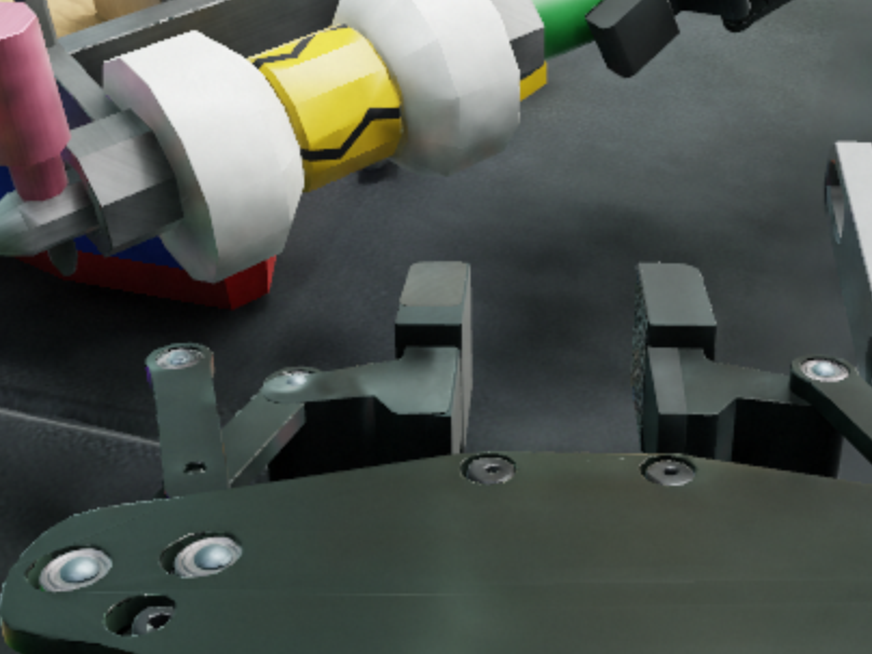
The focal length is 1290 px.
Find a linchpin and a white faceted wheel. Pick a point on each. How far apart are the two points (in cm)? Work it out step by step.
Linchpin: pixel (14, 132), depth ~ 22.8 cm
White faceted wheel: pixel (173, 89), depth ~ 24.1 cm
Gap across the image ~ 2.6 cm
Depth gap = 24.1 - 22.8 = 1.3 cm
Straight-line distance = sqrt(gap across the image**2 + depth gap**2) = sqrt(2.6**2 + 1.3**2) = 2.9 cm
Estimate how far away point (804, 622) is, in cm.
9.6
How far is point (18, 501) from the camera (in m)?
0.321
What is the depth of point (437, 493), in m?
0.112
